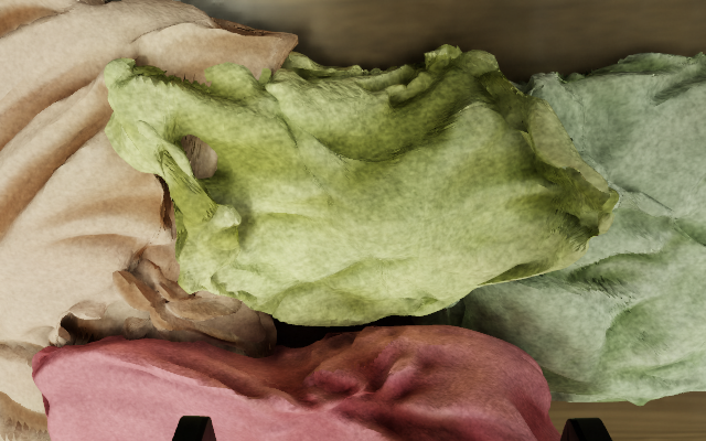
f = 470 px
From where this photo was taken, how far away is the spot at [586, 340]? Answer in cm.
~22.8cm.
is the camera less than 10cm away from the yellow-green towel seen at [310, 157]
No.
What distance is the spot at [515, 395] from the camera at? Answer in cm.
~20.4cm.
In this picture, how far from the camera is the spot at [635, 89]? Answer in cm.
~19.1cm.
